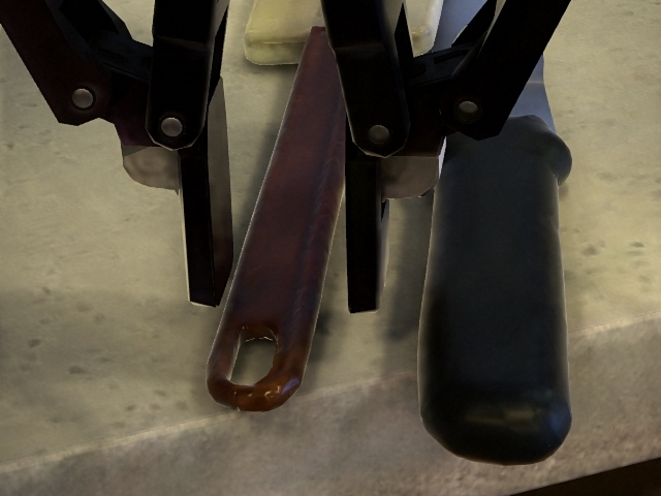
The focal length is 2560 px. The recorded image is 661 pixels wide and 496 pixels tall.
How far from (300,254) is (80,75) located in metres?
0.078

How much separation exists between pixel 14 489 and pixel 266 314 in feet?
0.227

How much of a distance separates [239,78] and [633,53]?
0.104 metres

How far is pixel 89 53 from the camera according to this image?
52.2 cm

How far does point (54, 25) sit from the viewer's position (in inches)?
20.35

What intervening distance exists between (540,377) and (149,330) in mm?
96

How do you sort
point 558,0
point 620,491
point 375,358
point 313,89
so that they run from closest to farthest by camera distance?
point 558,0 < point 375,358 < point 313,89 < point 620,491

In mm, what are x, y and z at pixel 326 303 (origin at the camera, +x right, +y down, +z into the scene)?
(-1, 12, 571)

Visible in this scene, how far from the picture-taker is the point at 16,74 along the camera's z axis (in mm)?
674

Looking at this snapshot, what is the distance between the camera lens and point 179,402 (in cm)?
53.8

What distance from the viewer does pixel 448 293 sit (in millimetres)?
541

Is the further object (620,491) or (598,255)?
(620,491)

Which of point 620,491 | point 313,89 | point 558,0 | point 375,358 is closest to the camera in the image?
point 558,0

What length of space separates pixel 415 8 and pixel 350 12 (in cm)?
17.5

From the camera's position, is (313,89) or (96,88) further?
(313,89)

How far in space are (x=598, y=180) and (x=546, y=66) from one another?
0.062 m

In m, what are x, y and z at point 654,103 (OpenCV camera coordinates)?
(0.082, -0.037, 0.649)

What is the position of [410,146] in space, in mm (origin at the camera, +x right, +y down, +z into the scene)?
(16, -21, 526)

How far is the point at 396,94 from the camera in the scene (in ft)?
1.689

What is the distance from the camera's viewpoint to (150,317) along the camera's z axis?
568 millimetres

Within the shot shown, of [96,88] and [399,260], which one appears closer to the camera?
[96,88]

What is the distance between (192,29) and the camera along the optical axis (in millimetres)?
509

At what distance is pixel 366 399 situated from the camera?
0.545 meters
